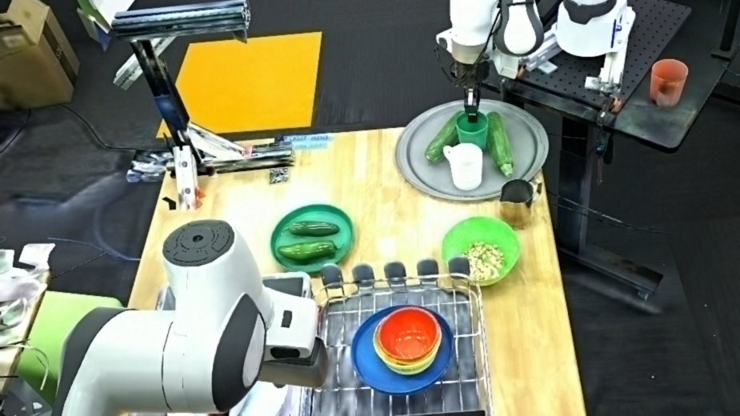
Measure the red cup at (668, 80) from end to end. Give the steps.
True size ≈ 11.3 cm
Opposite edges: (667, 107), (670, 59)
Apparent size = sqrt((670 - 667)^2 + (107 - 59)^2) = 48 px
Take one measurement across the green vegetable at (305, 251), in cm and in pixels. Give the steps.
True size ≈ 13.1 cm
Opposite edges: (279, 254), (341, 248)
Apparent size = sqrt((341 - 279)^2 + (254 - 248)^2) = 62 px
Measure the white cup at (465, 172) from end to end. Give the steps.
True size ≈ 10.5 cm
Opposite edges: (461, 144), (468, 190)
Apparent size = sqrt((468 - 461)^2 + (190 - 144)^2) = 47 px
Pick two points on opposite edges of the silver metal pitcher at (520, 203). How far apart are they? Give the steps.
True size ≈ 10.4 cm
Opposite edges: (520, 179), (520, 228)
Apparent size = 228 - 179 = 49 px
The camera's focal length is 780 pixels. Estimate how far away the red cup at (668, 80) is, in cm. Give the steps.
Depth = focal length * true size / apparent size = 780 * 11.3 / 48 = 183.6 cm
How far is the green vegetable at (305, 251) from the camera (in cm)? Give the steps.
Depth = focal length * true size / apparent size = 780 * 13.1 / 62 = 164.8 cm
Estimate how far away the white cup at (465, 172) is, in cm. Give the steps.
Depth = focal length * true size / apparent size = 780 * 10.5 / 47 = 174.3 cm
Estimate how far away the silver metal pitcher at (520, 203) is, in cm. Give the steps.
Depth = focal length * true size / apparent size = 780 * 10.4 / 49 = 165.6 cm
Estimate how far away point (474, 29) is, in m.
1.601
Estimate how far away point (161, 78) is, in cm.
165.5
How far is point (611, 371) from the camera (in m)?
2.227
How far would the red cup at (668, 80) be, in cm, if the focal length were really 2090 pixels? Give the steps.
Depth = focal length * true size / apparent size = 2090 * 11.3 / 48 = 492.0 cm
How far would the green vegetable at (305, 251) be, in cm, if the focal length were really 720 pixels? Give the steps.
Depth = focal length * true size / apparent size = 720 * 13.1 / 62 = 152.1 cm
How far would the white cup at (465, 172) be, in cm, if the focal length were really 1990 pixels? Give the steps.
Depth = focal length * true size / apparent size = 1990 * 10.5 / 47 = 444.6 cm
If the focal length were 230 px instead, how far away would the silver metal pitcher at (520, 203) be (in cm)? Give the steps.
Depth = focal length * true size / apparent size = 230 * 10.4 / 49 = 48.8 cm
